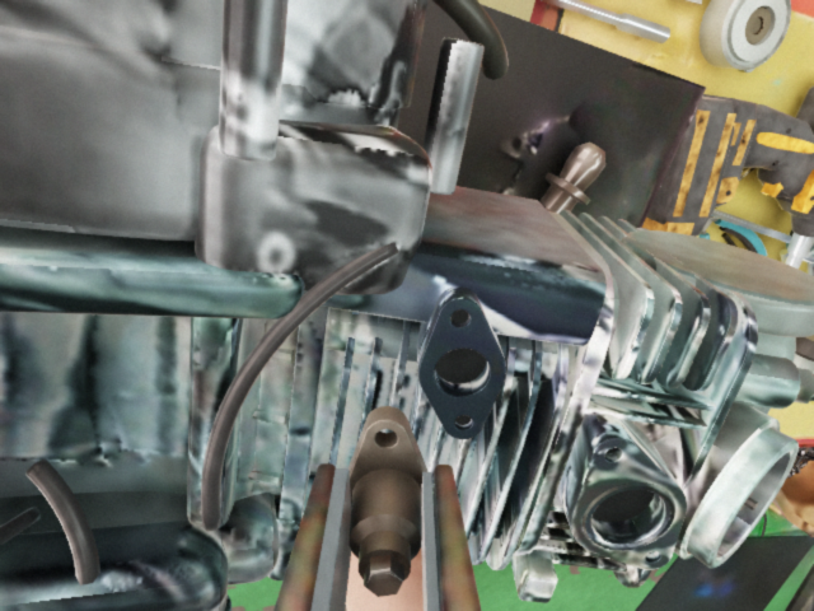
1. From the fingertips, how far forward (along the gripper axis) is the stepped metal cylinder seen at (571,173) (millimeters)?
The stepped metal cylinder seen at (571,173): 254mm.
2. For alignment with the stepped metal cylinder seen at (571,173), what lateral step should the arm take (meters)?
0.108m to the right, approximately.
